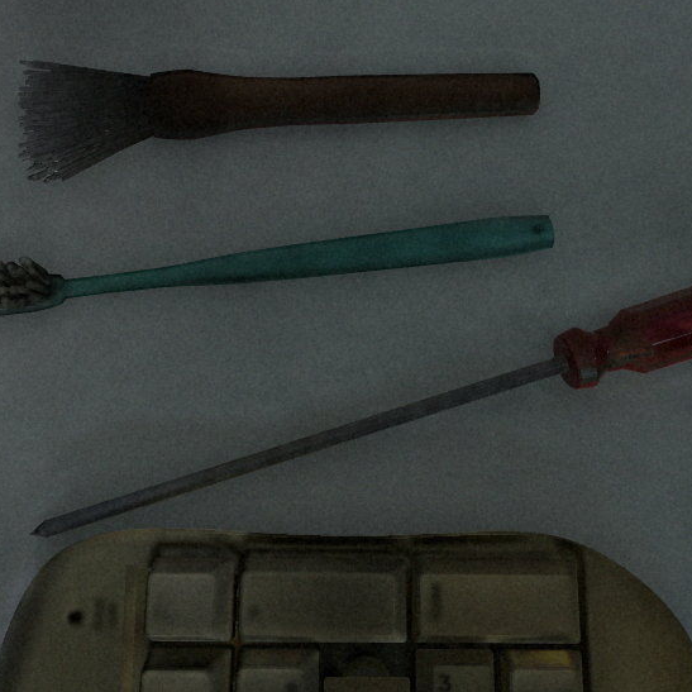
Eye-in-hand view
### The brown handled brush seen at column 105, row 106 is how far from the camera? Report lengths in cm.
Depth: 18.2cm.

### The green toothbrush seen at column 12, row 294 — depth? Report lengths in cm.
Roughly 16.7cm from the viewpoint.

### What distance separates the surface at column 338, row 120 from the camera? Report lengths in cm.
Depth: 18.5cm.

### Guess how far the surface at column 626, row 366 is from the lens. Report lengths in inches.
It's 6.3in away.

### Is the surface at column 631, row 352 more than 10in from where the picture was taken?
no

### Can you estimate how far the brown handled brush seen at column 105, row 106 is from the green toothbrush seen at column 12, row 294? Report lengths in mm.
~60mm

